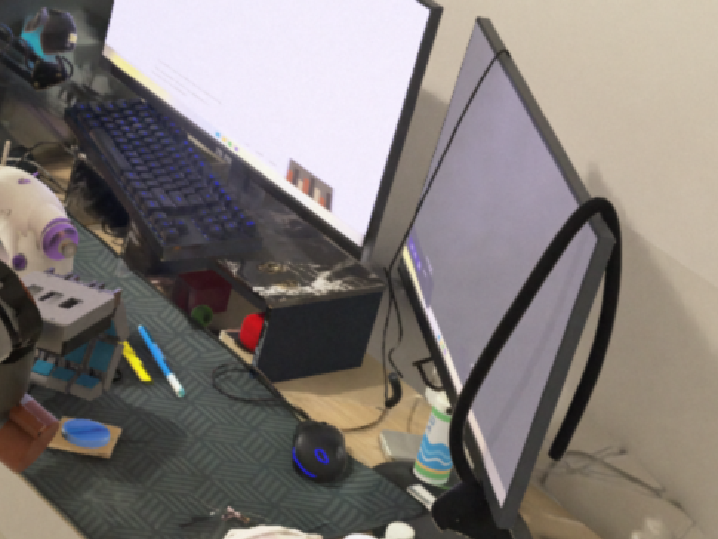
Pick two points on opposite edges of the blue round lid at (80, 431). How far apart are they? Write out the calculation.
Real span: about 5.2 cm
Edges: (62, 429), (109, 436)
Span in the image = sqrt((109 - 62)^2 + (436 - 429)^2) = 48 px
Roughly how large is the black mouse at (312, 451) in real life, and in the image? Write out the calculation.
Real span: about 6.1 cm
Edges: (293, 451), (346, 451)
Span in the image = 346 - 293 = 53 px
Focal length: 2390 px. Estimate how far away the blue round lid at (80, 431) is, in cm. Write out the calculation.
Depth = focal length * real span / span in the image = 2390 * 5.2 / 48 = 258.9 cm
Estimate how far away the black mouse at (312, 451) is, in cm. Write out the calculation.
Depth = focal length * real span / span in the image = 2390 * 6.1 / 53 = 275.1 cm
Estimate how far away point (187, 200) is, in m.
2.936
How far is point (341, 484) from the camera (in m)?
2.723
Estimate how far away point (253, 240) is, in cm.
290.0
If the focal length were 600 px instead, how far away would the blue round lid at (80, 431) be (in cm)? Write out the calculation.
Depth = focal length * real span / span in the image = 600 * 5.2 / 48 = 65.0 cm
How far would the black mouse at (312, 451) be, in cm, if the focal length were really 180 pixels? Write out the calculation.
Depth = focal length * real span / span in the image = 180 * 6.1 / 53 = 20.7 cm
